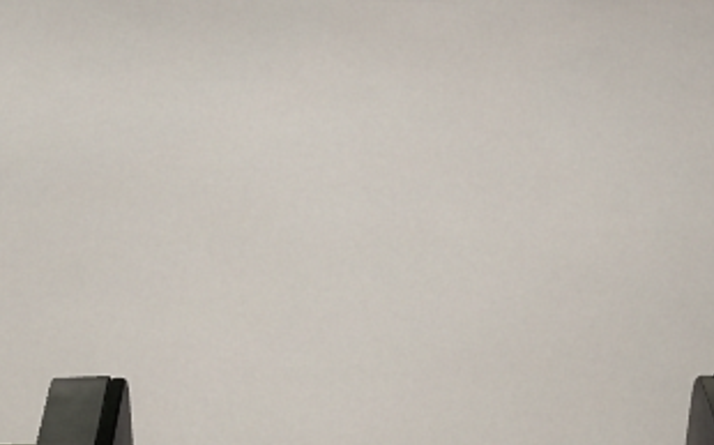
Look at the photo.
Input: Depth of point 222,146 from the viewer? (in centimeters)
Output: 43.2
Input: Depth of point 192,268 from the viewer? (in centimeters)
Output: 38.9
Input: Depth of point 378,305 from the viewer? (in centimeters)
Output: 37.8
Input: Depth of point 178,340 from the viewer? (in centimeters)
Output: 36.8
Input: Depth of point 118,169 from the viewer? (in centimeters)
Output: 42.3
Input: Depth of point 56,134 from the viewer? (in centimeters)
Output: 43.6
